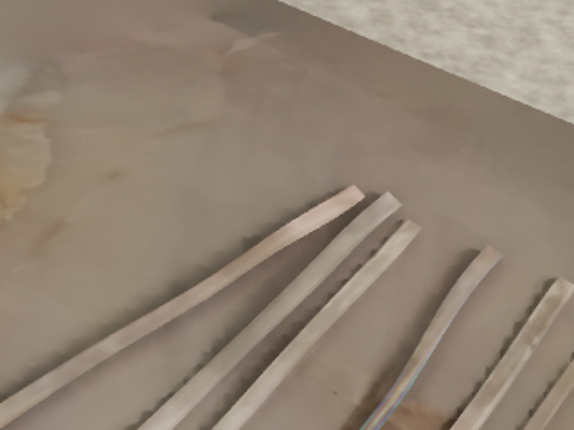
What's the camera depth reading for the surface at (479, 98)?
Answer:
1.085 m.
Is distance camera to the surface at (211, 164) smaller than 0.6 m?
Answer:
No.
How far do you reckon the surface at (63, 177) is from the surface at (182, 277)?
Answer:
0.091 m.
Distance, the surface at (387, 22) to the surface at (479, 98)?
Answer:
1.329 m.
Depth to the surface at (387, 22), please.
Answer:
2.403 m.
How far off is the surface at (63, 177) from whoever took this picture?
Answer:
0.987 m.
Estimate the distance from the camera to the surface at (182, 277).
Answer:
0.939 m.
